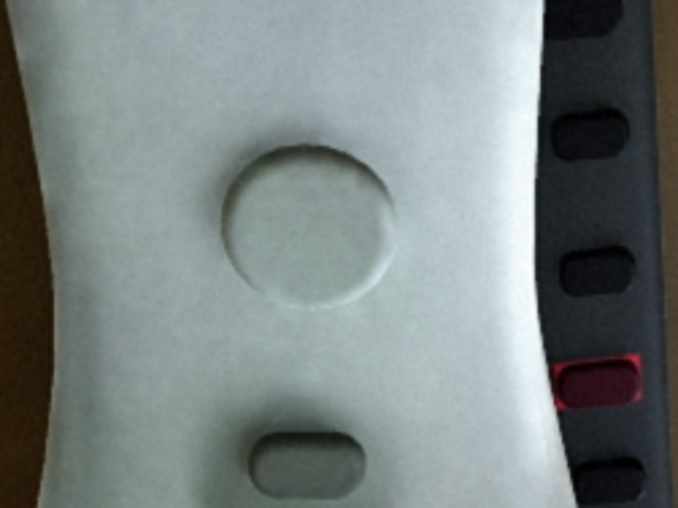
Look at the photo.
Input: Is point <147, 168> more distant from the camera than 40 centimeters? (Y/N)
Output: N
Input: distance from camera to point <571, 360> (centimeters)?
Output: Roughly 20.1 centimeters.
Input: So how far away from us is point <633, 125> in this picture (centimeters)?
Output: That's 19.2 centimeters.
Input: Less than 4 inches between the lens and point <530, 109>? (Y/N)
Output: N
